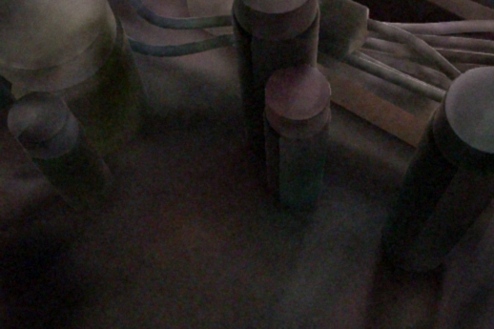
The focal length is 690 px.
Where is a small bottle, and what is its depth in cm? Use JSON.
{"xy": [76, 177], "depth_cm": 30.8}
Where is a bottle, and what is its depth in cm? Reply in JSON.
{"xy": [445, 210], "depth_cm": 25.4}
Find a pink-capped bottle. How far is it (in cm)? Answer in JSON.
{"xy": [302, 112], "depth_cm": 26.3}
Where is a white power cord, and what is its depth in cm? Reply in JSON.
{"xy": [343, 30], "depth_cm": 32.6}
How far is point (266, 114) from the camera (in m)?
0.28
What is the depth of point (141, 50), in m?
0.34
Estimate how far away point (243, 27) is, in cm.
25.5
